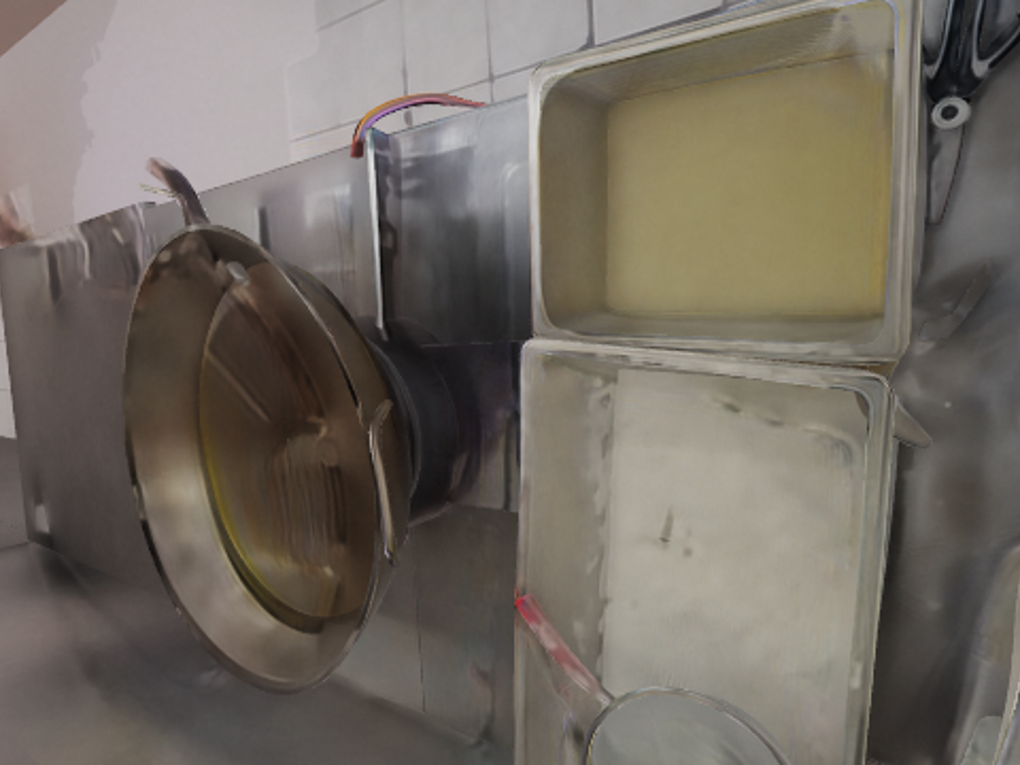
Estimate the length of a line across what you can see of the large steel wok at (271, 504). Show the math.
Real span: about 53.0 cm
Opposite edges: (248, 238), (289, 694)
Span in pixels = sqrt((289 - 248)^2 + (694 - 238)^2) = 458 px
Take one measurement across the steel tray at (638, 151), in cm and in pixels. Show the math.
Real span: about 32.2 cm
Opposite edges: (529, 182), (926, 182)
Span in pixels = 926 - 529 = 397 px
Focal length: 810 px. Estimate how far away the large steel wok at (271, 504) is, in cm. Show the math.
Depth = focal length * real span / span in pixels = 810 * 53.0 / 458 = 93.7 cm
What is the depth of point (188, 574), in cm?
108.5
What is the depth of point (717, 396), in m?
0.787
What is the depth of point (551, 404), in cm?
81.0
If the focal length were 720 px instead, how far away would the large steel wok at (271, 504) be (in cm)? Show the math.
Depth = focal length * real span / span in pixels = 720 * 53.0 / 458 = 83.3 cm
